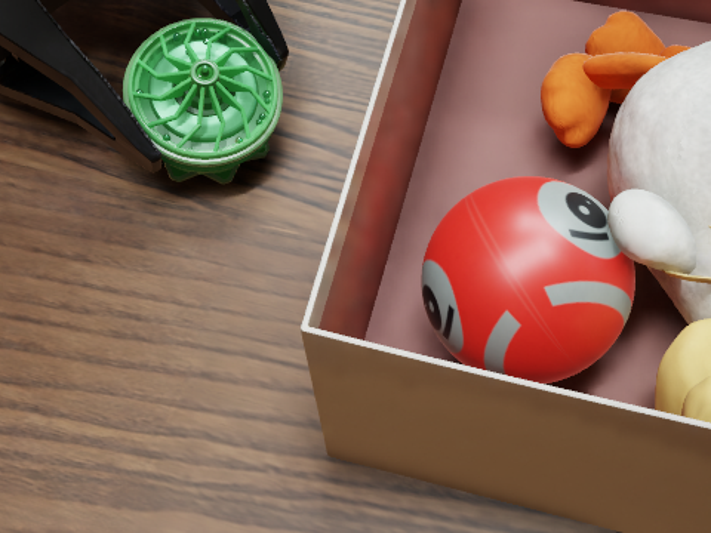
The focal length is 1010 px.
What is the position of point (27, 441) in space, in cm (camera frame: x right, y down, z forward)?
(-9.9, 5.3, 30.4)

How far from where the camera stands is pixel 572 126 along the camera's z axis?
316 millimetres

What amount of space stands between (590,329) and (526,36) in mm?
140

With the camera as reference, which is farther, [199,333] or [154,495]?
[199,333]

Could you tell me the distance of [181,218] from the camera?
33.8 cm

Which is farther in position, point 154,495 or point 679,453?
point 154,495

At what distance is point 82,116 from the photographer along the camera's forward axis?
0.327 metres

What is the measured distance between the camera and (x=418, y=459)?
0.904ft

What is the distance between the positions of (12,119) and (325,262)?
186mm

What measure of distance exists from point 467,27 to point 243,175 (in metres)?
0.099

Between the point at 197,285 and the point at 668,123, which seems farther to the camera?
the point at 197,285

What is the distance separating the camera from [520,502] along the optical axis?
0.937 feet

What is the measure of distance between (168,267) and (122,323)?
0.024 meters

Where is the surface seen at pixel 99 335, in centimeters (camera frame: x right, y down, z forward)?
(-8.1, 2.2, 32.0)

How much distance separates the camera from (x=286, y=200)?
34.0cm

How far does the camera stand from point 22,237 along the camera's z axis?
0.337 m

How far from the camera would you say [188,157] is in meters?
0.320
